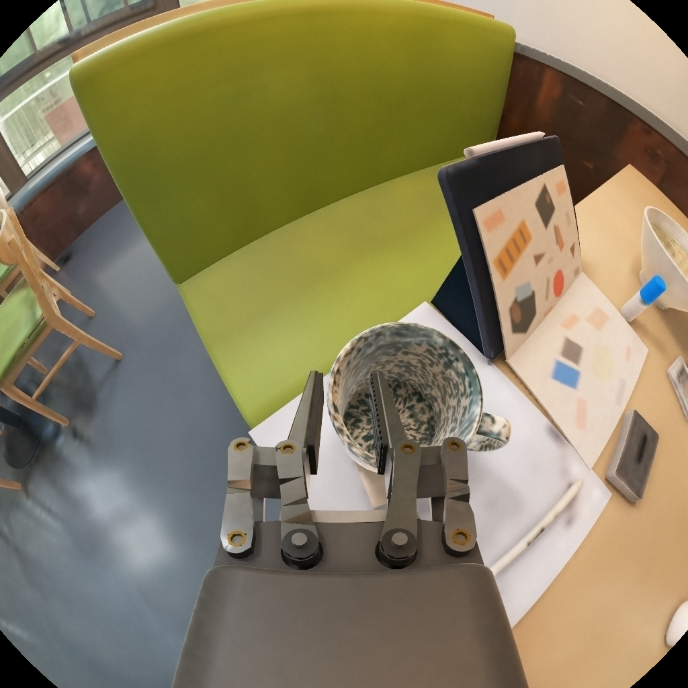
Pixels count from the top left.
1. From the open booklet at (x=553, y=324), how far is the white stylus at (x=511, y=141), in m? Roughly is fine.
0.20 m
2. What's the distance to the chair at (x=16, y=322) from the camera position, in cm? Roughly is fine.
64 cm
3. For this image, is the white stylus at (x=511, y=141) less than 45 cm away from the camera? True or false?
true
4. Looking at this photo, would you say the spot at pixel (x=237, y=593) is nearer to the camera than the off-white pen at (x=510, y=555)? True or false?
true
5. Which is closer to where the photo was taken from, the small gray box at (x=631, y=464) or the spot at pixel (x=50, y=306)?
the small gray box at (x=631, y=464)
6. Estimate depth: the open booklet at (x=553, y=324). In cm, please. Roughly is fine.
29 cm
